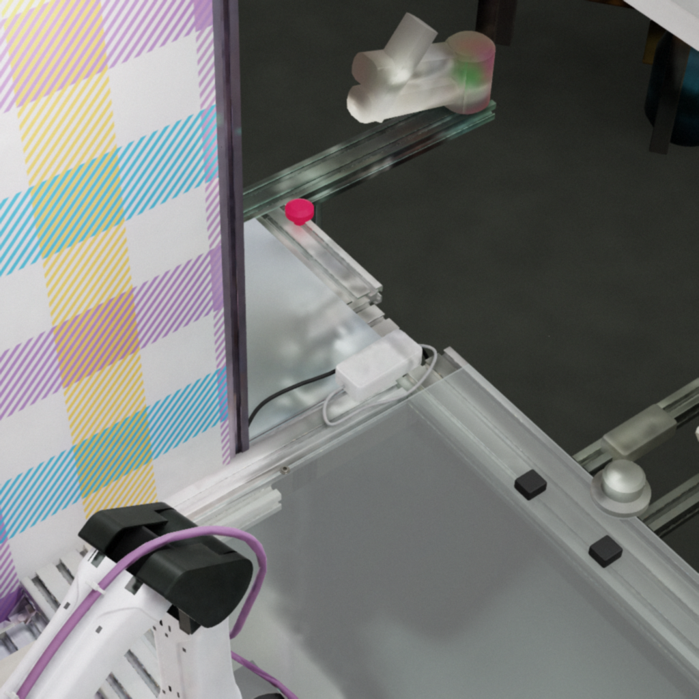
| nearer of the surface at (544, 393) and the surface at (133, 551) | surface at (133, 551) |
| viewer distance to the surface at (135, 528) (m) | 1.23 |
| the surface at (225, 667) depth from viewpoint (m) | 1.39 |
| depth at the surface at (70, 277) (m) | 1.48 |
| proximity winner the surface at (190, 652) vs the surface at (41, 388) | surface at (190, 652) |
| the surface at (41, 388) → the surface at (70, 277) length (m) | 0.13 |
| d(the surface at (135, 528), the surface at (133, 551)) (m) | 0.04 |
